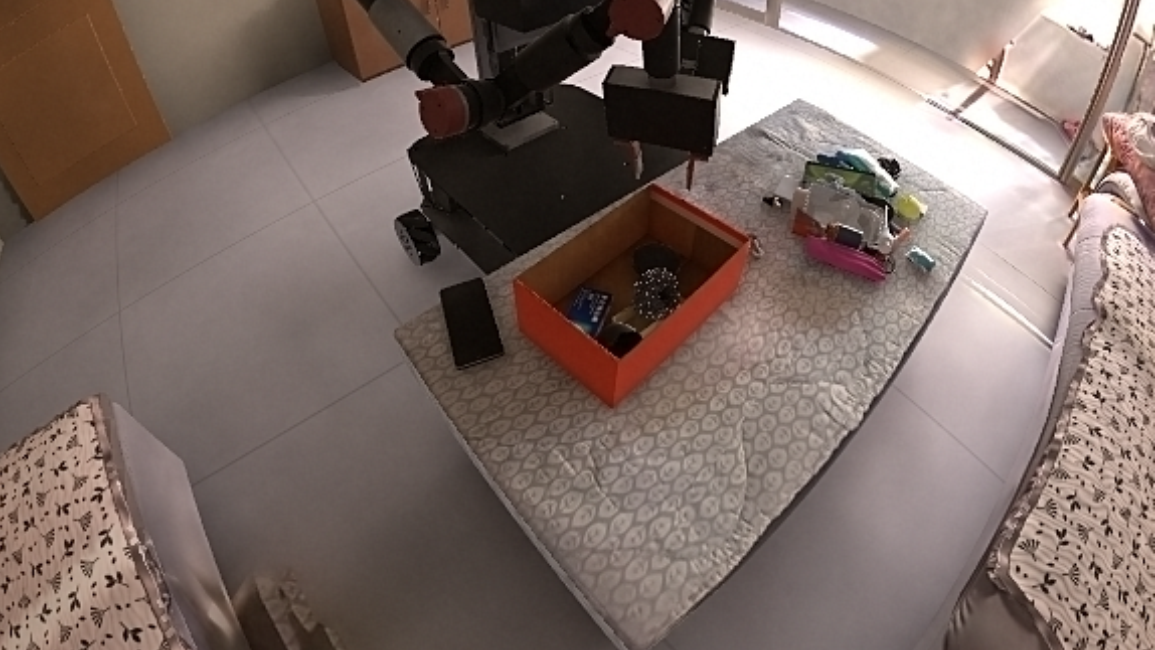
the clear plastic case located at (852, 216) depth - 81.6cm.
the black smartphone located at (475, 331) est. width - 7.3cm.
Distance (the clear plastic case located at (852, 216), the steel wool scourer located at (658, 286)) - 42.9cm.
